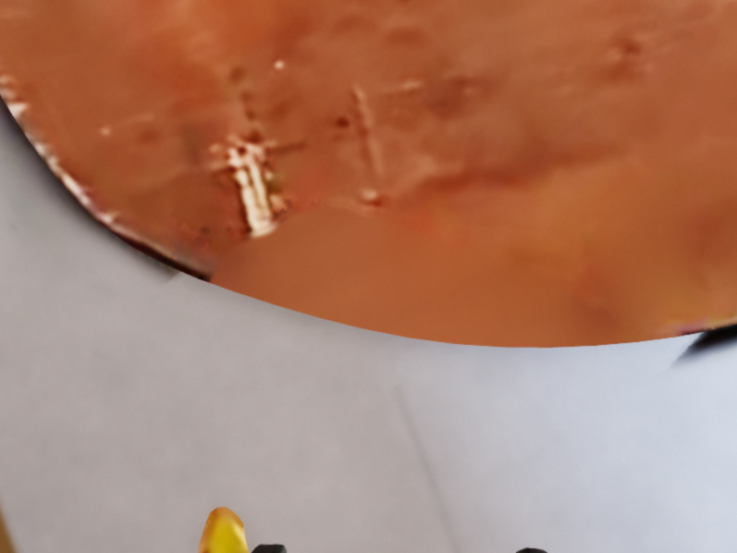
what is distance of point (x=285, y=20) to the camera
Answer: Around 182 millimeters
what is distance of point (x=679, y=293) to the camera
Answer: Around 165 millimeters
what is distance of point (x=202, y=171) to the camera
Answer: Around 181 millimeters
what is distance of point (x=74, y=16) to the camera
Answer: Around 189 millimeters
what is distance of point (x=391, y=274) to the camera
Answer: Around 174 millimeters
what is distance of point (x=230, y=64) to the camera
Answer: Around 182 millimeters
